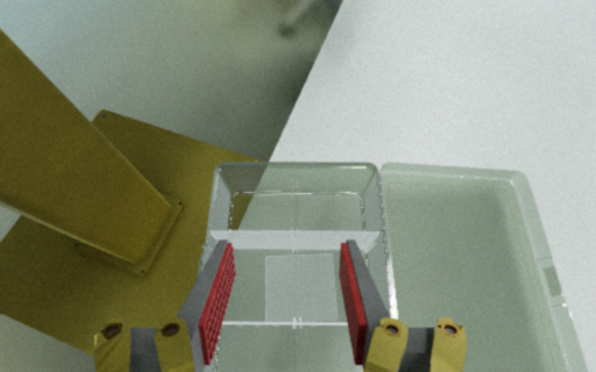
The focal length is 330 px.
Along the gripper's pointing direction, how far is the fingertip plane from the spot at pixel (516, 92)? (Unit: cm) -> 18.6 centimetres more.
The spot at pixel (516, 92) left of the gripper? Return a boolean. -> False
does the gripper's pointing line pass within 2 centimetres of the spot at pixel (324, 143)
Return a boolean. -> False
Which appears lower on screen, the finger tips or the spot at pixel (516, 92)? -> The finger tips are lower in the photo.
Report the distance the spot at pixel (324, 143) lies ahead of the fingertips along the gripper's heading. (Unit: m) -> 0.143 metres from the fingertips.
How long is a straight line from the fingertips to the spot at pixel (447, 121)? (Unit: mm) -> Approximately 220 millimetres.
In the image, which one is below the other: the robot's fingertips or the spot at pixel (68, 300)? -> The spot at pixel (68, 300) appears below the robot's fingertips in the image.
